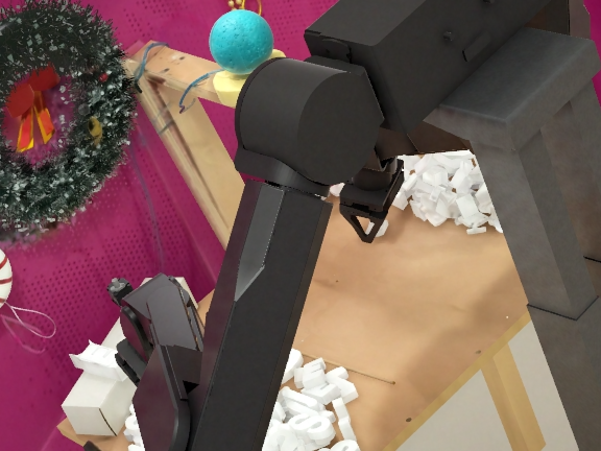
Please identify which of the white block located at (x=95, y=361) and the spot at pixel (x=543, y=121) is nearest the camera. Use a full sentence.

In this photo, of the white block located at (x=95, y=361) and the spot at pixel (x=543, y=121), the one closer to the camera is the spot at pixel (x=543, y=121).

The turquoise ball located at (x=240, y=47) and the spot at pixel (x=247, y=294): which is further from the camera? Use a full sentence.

Between the turquoise ball located at (x=240, y=47) and the spot at pixel (x=247, y=294), the greater distance from the camera belongs to the turquoise ball located at (x=240, y=47).

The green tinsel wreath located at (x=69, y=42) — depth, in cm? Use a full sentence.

Relative to the camera, the green tinsel wreath located at (x=69, y=42) sits at a depth of 293 cm.

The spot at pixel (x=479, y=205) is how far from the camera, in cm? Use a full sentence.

The spot at pixel (x=479, y=205) sits 305 cm from the camera.

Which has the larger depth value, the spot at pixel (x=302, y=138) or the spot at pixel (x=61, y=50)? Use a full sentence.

Comparing the spot at pixel (x=61, y=50) and the spot at pixel (x=302, y=138), the more distant object is the spot at pixel (x=61, y=50).

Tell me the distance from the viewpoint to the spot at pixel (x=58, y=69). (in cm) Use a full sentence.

Relative to the camera, the spot at pixel (x=58, y=69) sits at a depth of 295 cm.

